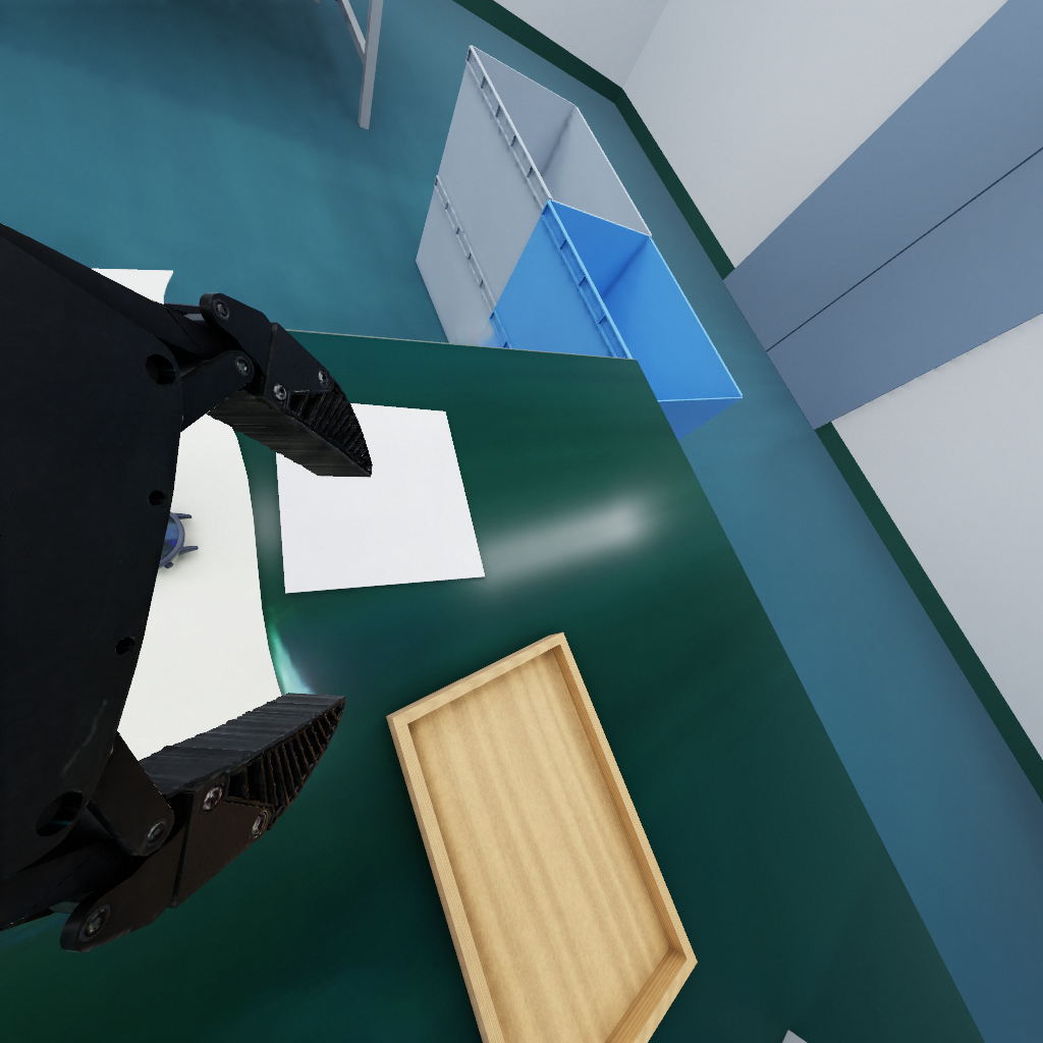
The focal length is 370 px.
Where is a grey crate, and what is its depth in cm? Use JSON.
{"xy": [535, 138], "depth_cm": 133.3}
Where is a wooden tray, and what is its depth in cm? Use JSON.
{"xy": [639, 844], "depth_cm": 31.1}
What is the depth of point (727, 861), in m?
0.369
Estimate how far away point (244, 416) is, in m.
0.117
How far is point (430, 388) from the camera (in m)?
0.412
